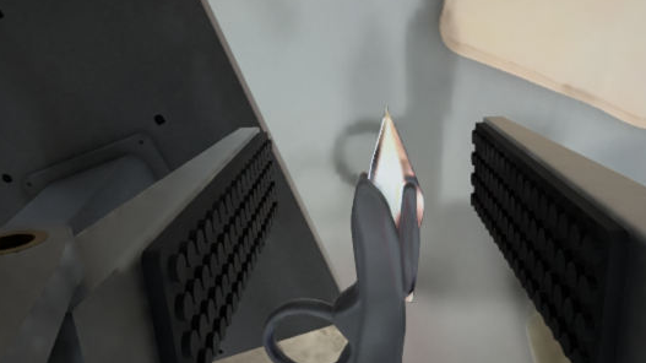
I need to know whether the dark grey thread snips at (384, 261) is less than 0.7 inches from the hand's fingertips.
nope

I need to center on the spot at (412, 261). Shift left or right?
right

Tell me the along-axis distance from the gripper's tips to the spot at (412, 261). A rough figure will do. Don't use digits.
one inch

